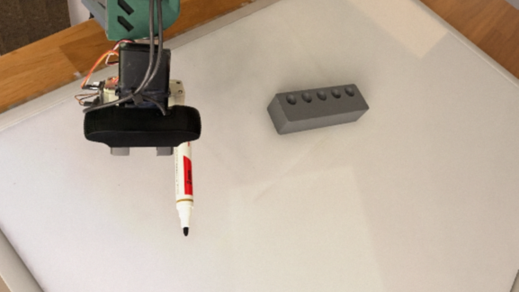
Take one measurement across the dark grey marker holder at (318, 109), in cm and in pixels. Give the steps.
Actual size ≈ 5.8 cm
Edge pixels: (314, 88), (321, 127)
Apparent size = √((321 − 314)² + (127 − 88)²) = 40 px
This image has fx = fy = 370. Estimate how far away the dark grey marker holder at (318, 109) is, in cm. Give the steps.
Distance = focal length × actual size ÷ apparent size = 370 × 5.8 ÷ 40 = 53.6 cm
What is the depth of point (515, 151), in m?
0.643
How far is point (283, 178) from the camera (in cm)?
47.8
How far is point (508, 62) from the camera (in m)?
0.810
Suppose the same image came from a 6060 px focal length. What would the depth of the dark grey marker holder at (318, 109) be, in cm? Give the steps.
Distance = focal length × actual size ÷ apparent size = 6060 × 5.8 ÷ 40 = 878.7 cm
